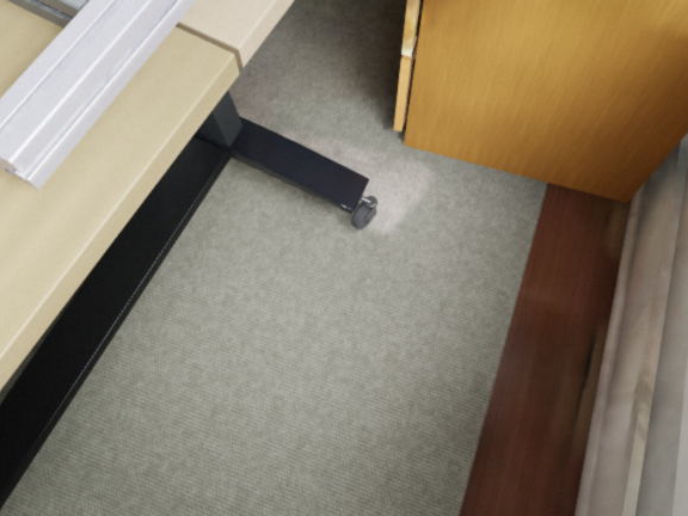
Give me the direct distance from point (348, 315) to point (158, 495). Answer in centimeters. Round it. approx. 44 centimeters
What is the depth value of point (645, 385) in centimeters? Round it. approx. 92 centimeters
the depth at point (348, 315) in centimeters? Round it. approx. 112 centimeters
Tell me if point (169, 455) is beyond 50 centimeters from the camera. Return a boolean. true
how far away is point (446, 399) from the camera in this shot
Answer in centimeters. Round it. approx. 106 centimeters
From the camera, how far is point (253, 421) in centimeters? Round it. approx. 105 centimeters
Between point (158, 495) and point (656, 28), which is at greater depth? point (158, 495)
